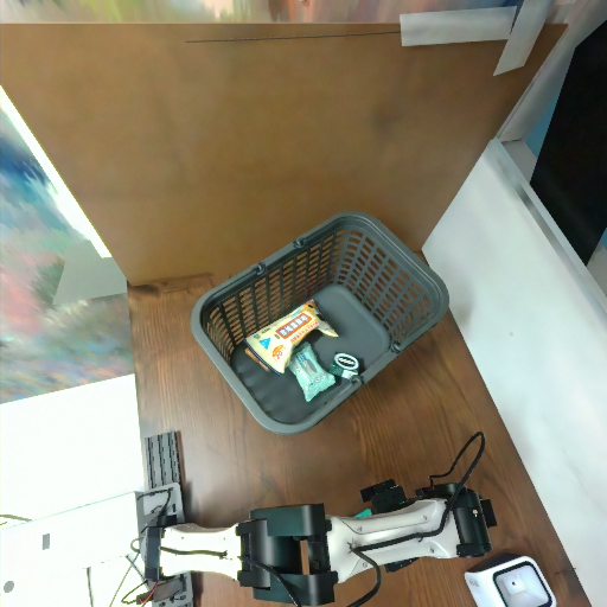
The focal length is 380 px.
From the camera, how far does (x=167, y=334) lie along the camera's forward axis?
3.059 feet

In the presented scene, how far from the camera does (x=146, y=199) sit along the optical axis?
2.408ft

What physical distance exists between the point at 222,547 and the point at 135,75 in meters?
0.65

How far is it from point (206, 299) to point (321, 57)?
42.3 cm

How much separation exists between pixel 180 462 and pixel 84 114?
2.186ft

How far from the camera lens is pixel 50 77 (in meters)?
0.51

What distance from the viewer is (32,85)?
1.686 ft

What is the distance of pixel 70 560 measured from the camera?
1.11 m

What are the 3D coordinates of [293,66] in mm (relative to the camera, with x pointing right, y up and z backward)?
(-15, 351, -564)

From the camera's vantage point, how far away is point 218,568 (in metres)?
0.49

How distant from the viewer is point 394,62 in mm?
589

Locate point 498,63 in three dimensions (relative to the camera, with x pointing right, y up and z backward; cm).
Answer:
(31.9, 39.3, -62.2)

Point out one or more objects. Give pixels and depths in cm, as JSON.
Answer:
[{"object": "dark green box", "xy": [342, 365], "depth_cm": 85.4}, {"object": "grey plastic basket", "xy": [280, 403], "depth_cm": 85.1}]

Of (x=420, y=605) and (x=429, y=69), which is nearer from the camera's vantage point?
(x=429, y=69)

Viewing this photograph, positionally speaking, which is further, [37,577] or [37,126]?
[37,577]

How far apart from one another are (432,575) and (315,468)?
0.30m

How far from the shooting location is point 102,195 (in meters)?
0.70

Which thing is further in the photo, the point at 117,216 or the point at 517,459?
the point at 517,459
